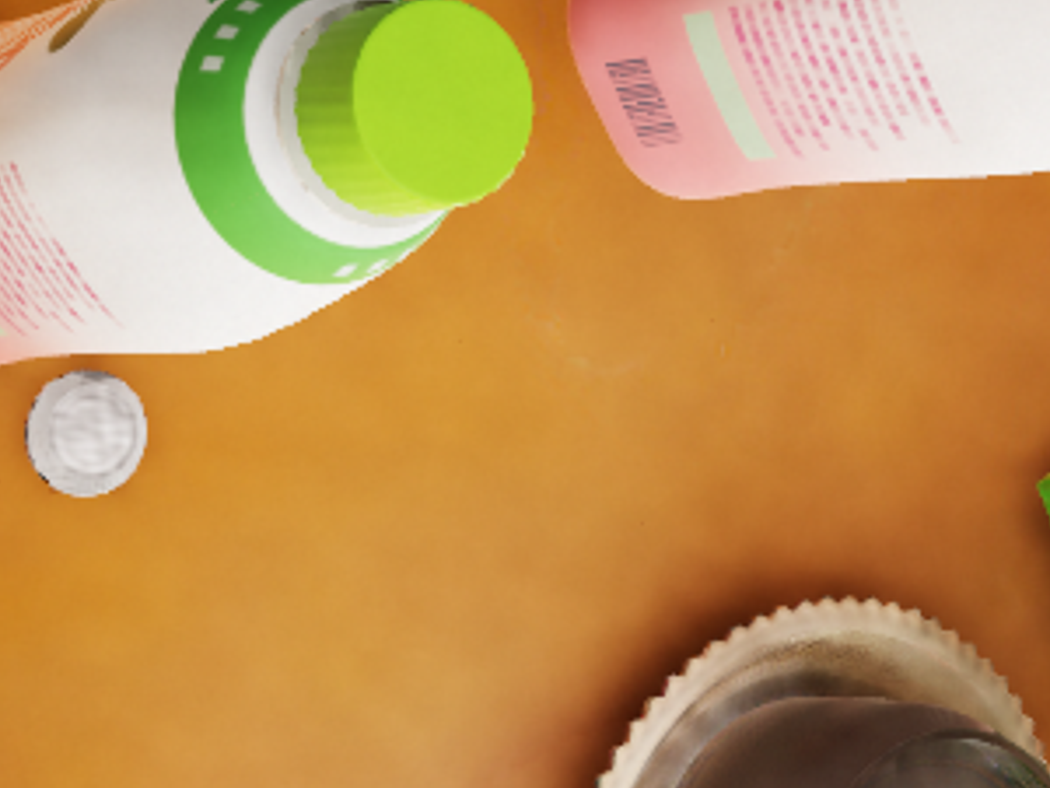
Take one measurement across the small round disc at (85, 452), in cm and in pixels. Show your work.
True span ≈ 2.5 cm
Edge pixels: (85, 372), (85, 497)
Span in pixels = 497 − 372 = 125 px
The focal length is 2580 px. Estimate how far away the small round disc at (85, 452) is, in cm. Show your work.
Distance from the camera = focal length × true span / span in pixels = 2580 × 2.5 / 125 = 51.6 cm
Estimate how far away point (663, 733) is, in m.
0.586
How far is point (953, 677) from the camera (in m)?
0.645
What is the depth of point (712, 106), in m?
0.506
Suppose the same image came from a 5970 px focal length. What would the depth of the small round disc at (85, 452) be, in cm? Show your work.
Distance from the camera = focal length × true span / span in pixels = 5970 × 2.5 / 125 = 119.4 cm
